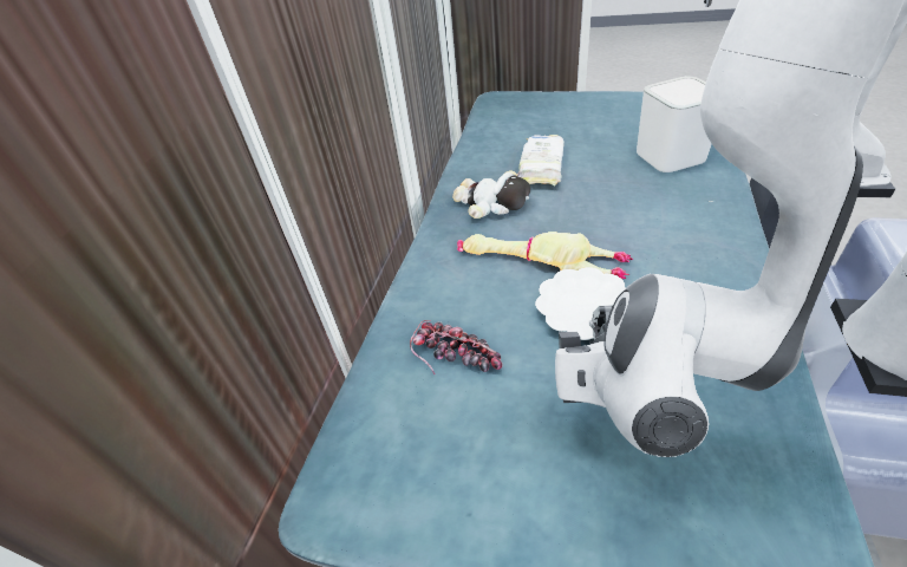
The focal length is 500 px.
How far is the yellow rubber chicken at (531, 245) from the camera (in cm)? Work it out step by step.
Physical size ≈ 30.8 cm
Edge pixels: (469, 237), (628, 260)
Apparent size = √((628 - 469)² + (260 - 237)²) = 161 px
Distance from the camera = focal length · physical size / apparent size = 500 · 30.8 / 161 = 95.7 cm
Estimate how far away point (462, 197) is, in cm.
113.3
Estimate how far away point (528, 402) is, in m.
0.75
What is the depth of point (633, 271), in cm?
93.5
